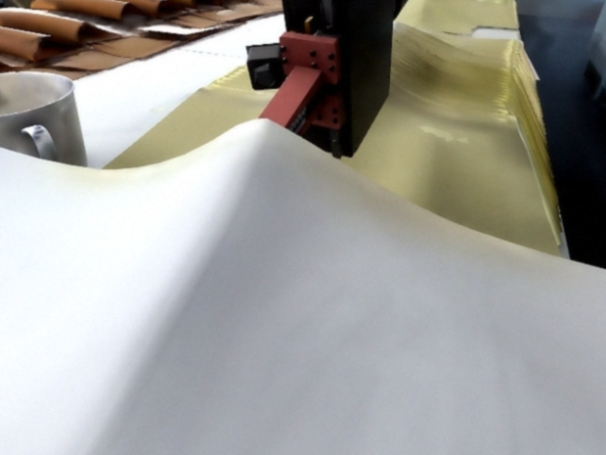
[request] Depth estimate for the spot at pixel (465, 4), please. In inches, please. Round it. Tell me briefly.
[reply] 55 inches.
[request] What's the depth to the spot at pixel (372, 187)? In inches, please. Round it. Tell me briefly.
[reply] 10 inches.
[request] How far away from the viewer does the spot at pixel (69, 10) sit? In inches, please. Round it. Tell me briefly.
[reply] Roughly 41 inches.
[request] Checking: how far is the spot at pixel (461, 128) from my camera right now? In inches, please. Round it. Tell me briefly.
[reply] About 23 inches.
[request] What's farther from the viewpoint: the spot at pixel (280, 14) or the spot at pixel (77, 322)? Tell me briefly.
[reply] The spot at pixel (280, 14), by depth.
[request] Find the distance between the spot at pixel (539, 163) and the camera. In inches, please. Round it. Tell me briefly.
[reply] Roughly 20 inches from the viewpoint.
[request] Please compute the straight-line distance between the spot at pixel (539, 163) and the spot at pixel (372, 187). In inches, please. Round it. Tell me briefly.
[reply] My estimate is 14 inches.
